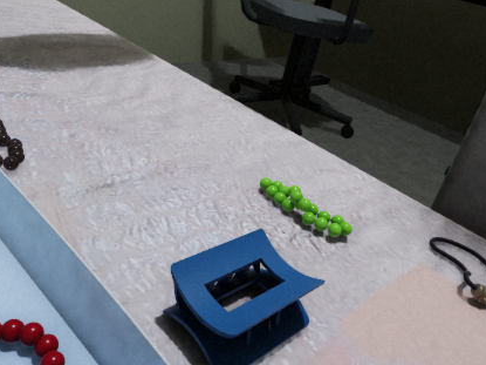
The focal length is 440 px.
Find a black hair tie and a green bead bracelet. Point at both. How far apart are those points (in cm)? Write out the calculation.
Black hair tie: at (480, 291), depth ≈ 27.6 cm
Green bead bracelet: at (302, 203), depth ≈ 31.9 cm
Offset in the image plane ≈ 11.7 cm
Depth offset = 31.9 - 27.6 = 4.3 cm
Distance = √(offset in the image plane² + depth offset²) = √(11.7² + 4.3²) = 12.5 cm
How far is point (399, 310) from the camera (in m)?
0.263
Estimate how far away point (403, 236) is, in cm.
33.8
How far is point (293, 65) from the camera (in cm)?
184.2
